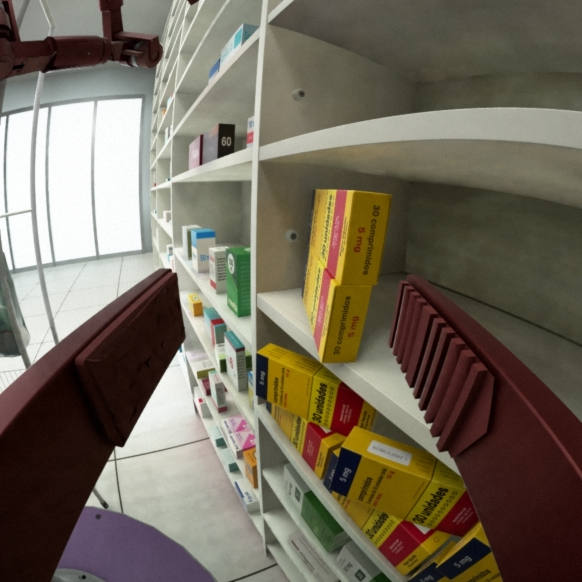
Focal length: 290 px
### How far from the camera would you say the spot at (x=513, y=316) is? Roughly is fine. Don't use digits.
twenty-five centimetres

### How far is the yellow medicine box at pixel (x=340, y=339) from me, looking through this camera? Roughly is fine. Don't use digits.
seventeen centimetres

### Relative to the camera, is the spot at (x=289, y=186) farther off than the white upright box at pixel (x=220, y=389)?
no

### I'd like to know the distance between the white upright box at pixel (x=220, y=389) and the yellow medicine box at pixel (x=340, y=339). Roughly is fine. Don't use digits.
fifty-seven centimetres

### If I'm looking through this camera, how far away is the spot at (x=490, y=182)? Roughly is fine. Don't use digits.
nineteen centimetres

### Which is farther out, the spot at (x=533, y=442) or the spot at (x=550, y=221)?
the spot at (x=550, y=221)

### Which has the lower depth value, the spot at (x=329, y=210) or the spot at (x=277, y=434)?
the spot at (x=329, y=210)

